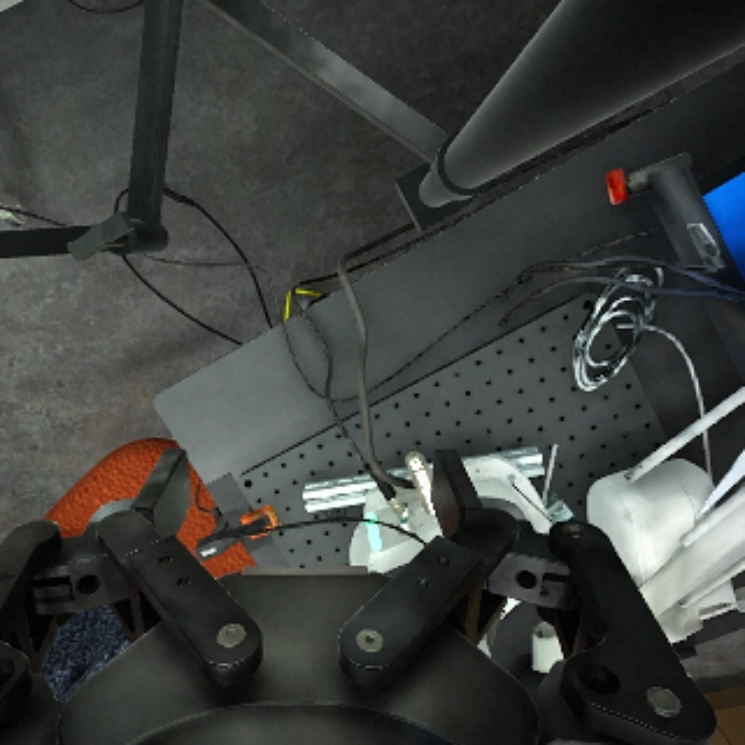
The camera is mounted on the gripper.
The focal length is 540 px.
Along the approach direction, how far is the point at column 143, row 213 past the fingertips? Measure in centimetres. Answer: 20.2 centimetres
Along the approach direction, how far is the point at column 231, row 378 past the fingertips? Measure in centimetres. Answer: 41.7 centimetres
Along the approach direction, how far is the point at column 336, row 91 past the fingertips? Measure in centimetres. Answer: 22.6 centimetres
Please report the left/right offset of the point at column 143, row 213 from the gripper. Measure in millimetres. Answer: left 120 millimetres
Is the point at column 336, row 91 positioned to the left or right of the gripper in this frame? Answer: right
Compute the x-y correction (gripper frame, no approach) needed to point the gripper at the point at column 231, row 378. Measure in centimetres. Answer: left 10.9 centimetres; down 12.3 centimetres
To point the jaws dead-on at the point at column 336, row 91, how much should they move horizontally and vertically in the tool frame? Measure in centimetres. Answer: right 1.1 centimetres; up 15.3 centimetres
